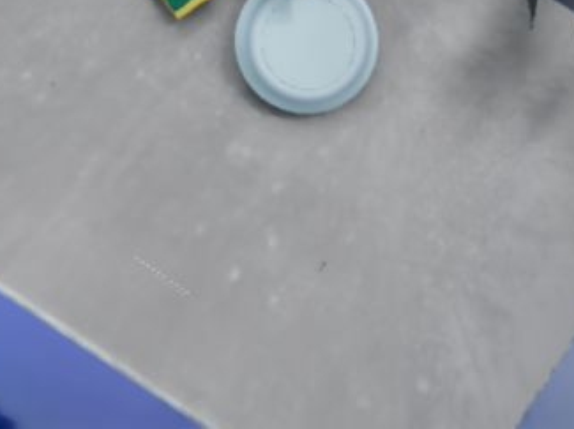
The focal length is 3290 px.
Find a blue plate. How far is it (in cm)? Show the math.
Location: (331, 34)
Endpoints: (235, 41), (377, 41)
Span in the image = 377 - 235 = 142 px
Actual span ~ 19.5 cm
Distance from the camera = focal length * actual span / span in the image = 3290 * 19.5 / 142 = 451.8 cm
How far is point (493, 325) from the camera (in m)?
4.402
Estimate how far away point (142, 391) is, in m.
5.159
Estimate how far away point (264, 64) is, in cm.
448.7
